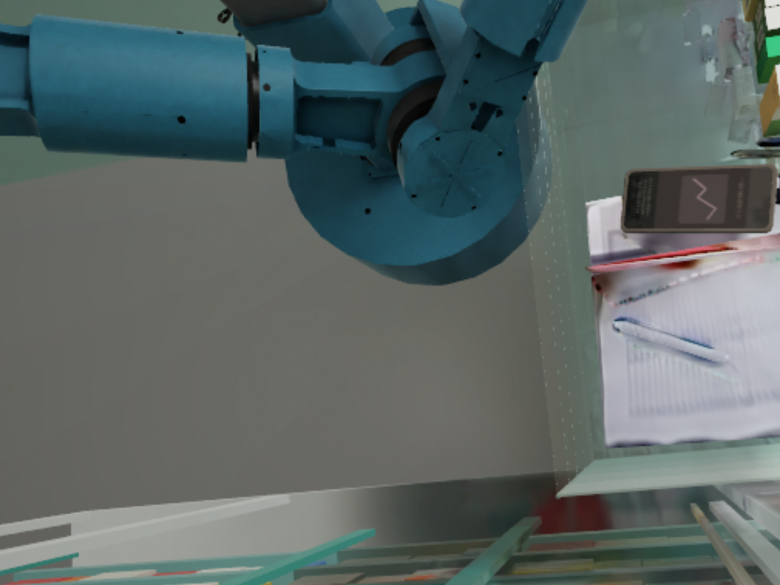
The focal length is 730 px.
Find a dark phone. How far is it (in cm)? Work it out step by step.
Pixel: (754, 209)
Opposite edges: (622, 198), (774, 198)
Apparent size = 774 - 622 = 152 px
Actual size ~ 16.2 cm
Distance = focal length * actual size / apparent size = 730 * 16.2 / 152 = 77.8 cm
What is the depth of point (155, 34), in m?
0.456
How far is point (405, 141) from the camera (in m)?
0.492
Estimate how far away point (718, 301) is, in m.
0.800
